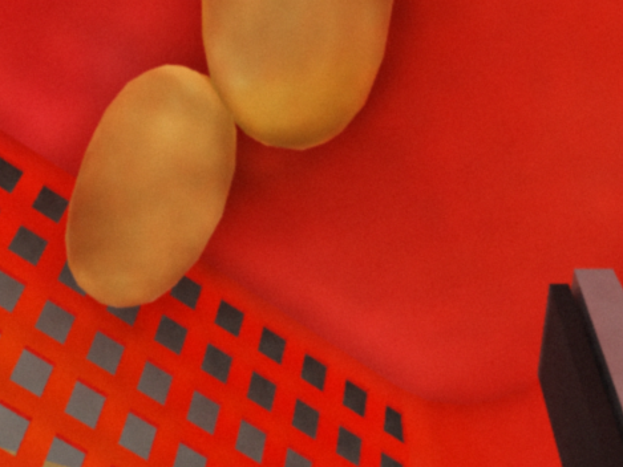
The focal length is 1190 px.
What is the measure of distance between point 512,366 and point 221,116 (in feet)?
0.28

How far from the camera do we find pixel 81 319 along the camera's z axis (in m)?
0.20

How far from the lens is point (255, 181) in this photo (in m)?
0.23

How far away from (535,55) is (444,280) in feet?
0.16

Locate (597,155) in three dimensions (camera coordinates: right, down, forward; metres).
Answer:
(0.054, -0.015, 0.227)

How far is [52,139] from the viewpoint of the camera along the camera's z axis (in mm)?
222

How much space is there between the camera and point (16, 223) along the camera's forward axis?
20.8 cm

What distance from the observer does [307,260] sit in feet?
0.77

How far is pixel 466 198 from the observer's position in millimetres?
230

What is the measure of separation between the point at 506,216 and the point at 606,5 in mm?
44

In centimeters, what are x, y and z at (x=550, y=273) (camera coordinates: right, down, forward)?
(4.7, 0.8, 23.7)

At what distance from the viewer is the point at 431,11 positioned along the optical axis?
8.43 inches

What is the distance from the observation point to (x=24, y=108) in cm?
21.9

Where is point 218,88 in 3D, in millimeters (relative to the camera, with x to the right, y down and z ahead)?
(-16, -24, 198)

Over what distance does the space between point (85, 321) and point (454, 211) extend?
0.07 m

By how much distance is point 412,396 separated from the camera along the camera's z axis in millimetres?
247

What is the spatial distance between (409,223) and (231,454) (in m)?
0.06
